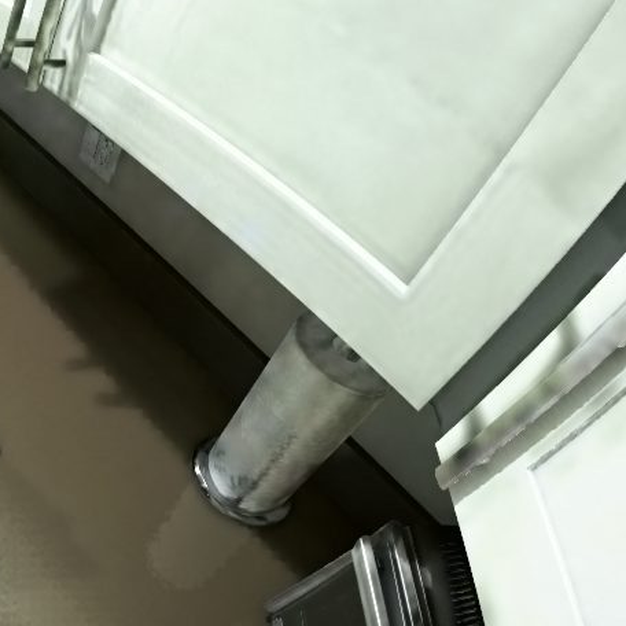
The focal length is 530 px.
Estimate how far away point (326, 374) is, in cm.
53.5
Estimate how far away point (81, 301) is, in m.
0.896
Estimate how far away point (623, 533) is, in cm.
18.6
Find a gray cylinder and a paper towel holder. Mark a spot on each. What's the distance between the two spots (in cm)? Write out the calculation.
Gray cylinder: at (291, 441), depth ≈ 60.6 cm
Paper towel holder: at (279, 514), depth ≈ 76.7 cm
Difference in the image plane ≈ 12.7 cm
Depth difference = 76.7 - 60.6 = 16.1 cm
Straight-line distance = √(difference in the image plane² + depth difference²) = √(12.7² + 16.1²) = 20.5 cm
